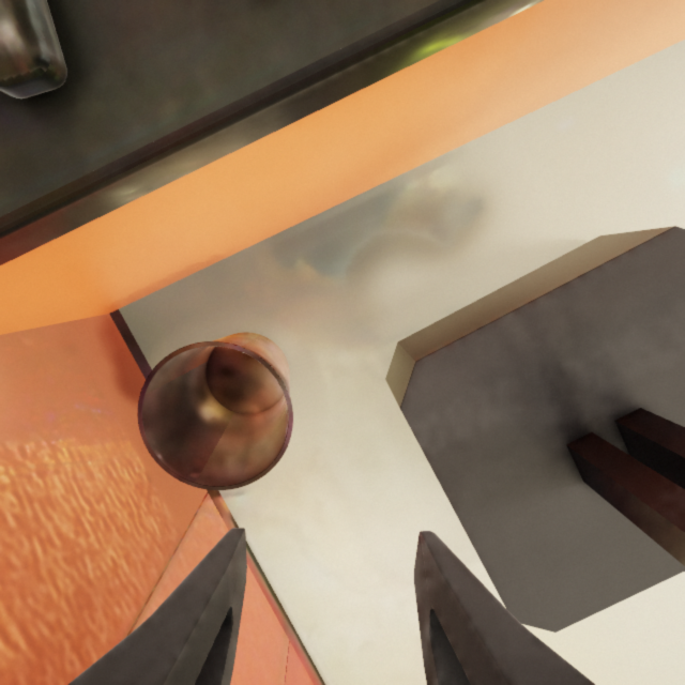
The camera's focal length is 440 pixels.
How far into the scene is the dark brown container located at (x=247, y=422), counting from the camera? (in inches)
38.2
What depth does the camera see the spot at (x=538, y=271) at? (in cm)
91.1
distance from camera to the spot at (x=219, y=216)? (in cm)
50.5
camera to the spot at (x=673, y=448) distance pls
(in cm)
65.0
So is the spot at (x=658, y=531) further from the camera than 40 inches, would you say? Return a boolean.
False
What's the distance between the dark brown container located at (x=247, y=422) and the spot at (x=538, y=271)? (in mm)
697
